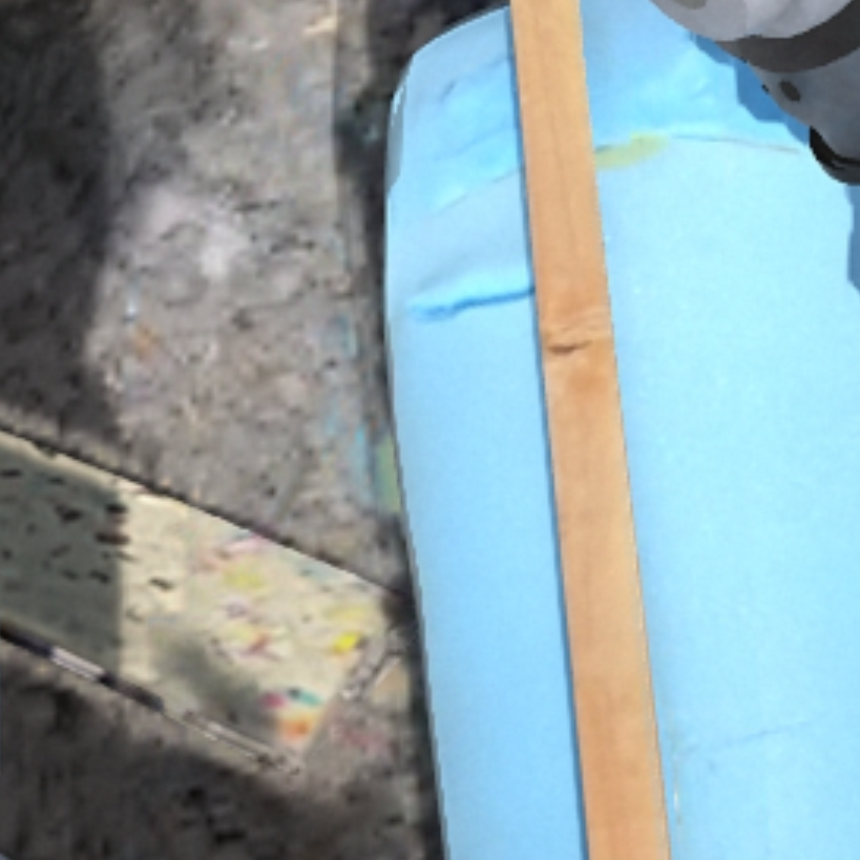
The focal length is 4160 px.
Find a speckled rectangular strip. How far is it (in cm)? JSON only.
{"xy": [155, 562], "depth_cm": 246.0}
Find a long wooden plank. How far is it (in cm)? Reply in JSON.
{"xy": [609, 653], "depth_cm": 156.0}
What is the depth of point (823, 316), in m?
1.695
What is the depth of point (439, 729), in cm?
162.7
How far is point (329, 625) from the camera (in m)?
2.426
